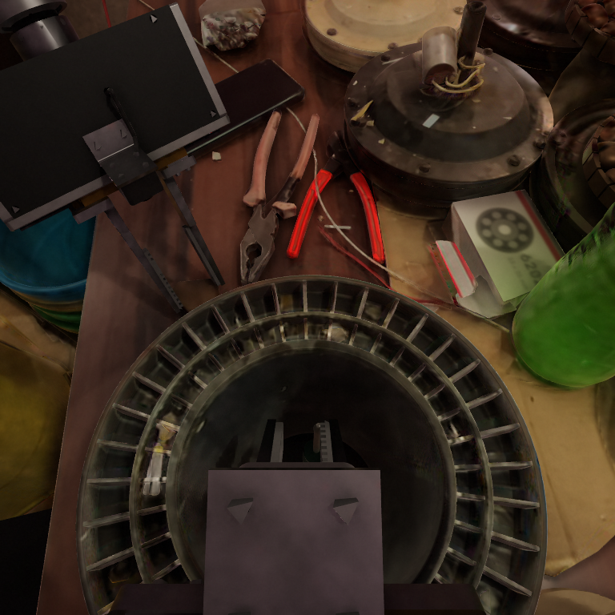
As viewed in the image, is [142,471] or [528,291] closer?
[142,471]

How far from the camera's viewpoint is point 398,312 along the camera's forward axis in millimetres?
192

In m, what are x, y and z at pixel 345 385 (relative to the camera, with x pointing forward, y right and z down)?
(0.209, 0.018, 0.037)

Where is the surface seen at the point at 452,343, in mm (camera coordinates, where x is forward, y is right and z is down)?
(181, 59, 15)

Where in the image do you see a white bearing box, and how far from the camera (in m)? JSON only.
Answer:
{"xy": [494, 228], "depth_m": 0.363}

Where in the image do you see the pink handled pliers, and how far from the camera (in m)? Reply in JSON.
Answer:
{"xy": [258, 221], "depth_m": 0.402}

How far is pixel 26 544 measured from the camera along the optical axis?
26.74 inches

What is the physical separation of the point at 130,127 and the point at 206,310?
0.168 m

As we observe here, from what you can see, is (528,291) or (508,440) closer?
(508,440)

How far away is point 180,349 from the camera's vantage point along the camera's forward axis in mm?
185

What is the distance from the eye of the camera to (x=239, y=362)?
0.567ft

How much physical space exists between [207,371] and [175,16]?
238mm

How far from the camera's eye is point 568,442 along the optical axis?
0.319 m

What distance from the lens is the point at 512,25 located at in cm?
46.4

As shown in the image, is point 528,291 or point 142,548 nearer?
point 142,548

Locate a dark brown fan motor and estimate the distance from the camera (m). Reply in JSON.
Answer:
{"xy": [467, 127], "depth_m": 0.367}

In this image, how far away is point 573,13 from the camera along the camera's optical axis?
38.5cm

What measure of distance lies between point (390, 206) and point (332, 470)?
37.8cm

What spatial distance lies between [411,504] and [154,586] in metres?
0.140

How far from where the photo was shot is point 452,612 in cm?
8.6

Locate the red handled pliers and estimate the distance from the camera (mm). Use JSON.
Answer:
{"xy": [335, 164], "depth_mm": 441}
